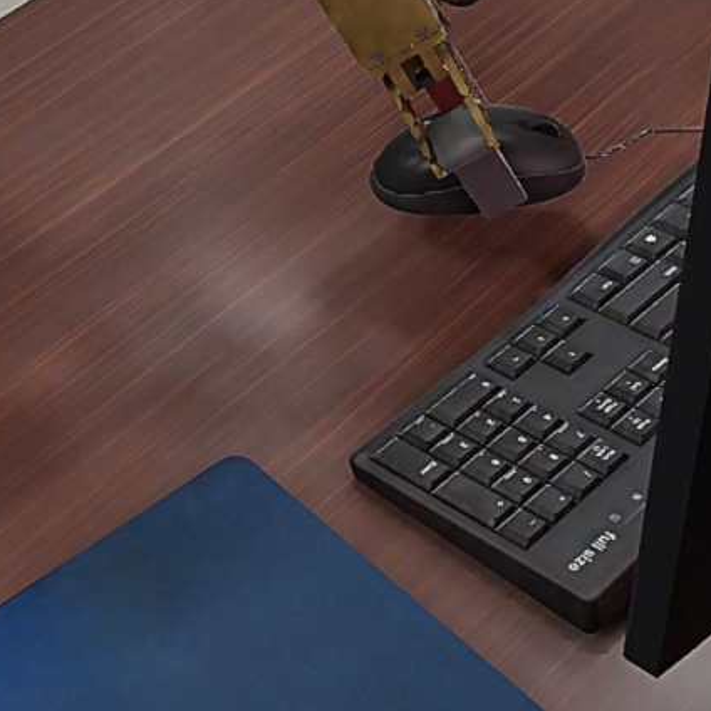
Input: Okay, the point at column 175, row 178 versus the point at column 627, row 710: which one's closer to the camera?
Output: the point at column 627, row 710
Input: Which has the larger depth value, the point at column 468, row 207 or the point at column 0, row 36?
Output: the point at column 0, row 36
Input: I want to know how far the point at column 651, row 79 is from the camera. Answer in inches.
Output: about 42.7 inches
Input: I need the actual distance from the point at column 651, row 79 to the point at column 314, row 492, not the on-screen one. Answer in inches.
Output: about 14.6 inches
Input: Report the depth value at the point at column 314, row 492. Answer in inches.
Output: about 34.1 inches
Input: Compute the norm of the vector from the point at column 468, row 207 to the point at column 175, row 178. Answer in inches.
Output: about 7.6 inches
